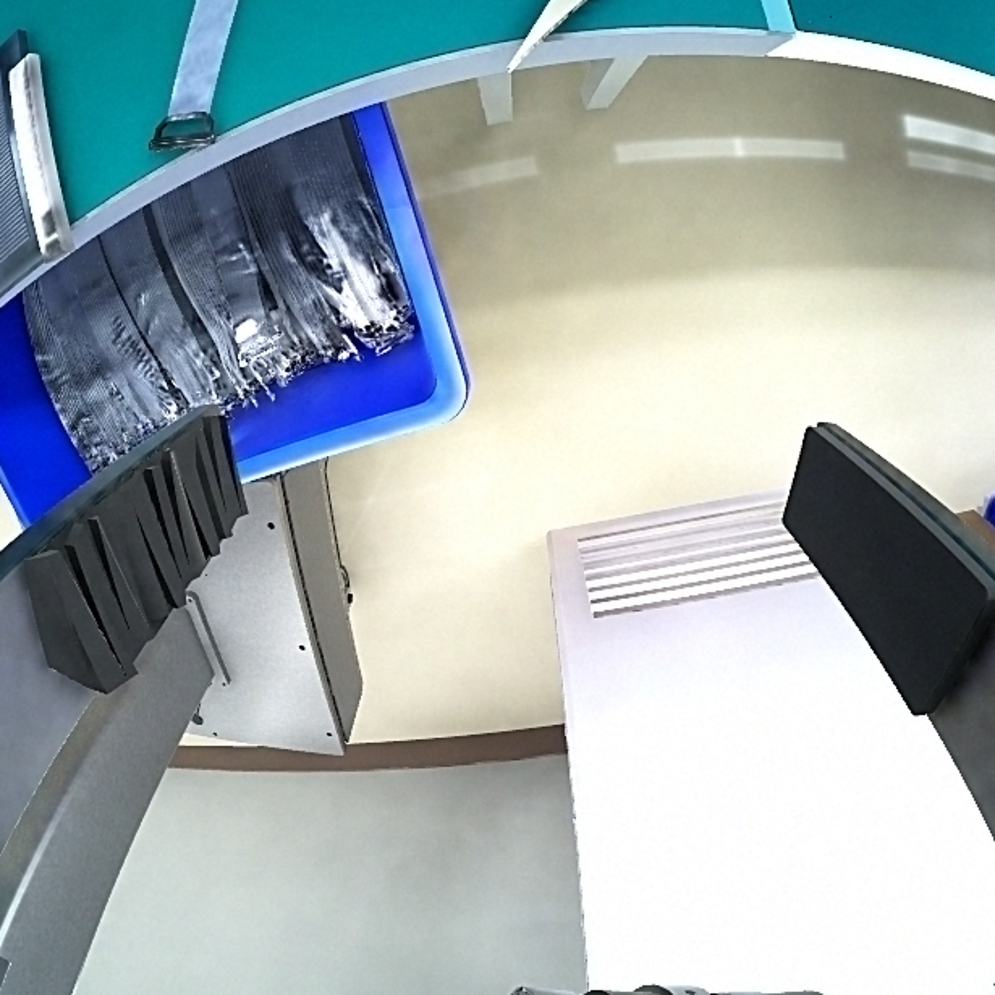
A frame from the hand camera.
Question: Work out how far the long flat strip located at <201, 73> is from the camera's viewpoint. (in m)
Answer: In camera coordinates, the long flat strip located at <201, 73> has a depth of 0.105 m.

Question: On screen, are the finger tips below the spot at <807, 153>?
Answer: Yes.

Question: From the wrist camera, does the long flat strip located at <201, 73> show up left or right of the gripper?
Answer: To center on the long flat strip located at <201, 73>, the arm must translate left.

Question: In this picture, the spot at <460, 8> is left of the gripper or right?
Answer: Relative to the end effector, the spot at <460, 8> falls on the left.

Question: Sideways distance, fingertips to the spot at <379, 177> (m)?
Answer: Measured sideways from the fingers, the position of the spot at <379, 177> is 0.073 m left.

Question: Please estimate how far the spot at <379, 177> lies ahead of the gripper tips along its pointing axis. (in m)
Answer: Along where the gripper points, the separation between its tips and the spot at <379, 177> is 0.223 m.

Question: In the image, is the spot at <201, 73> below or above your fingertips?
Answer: The spot at <201, 73> appears above the fingertips in the image.

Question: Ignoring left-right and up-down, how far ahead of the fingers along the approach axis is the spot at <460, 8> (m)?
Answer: Measured along the approach axis, the fingertips are short of the spot at <460, 8> by 0.089 m.

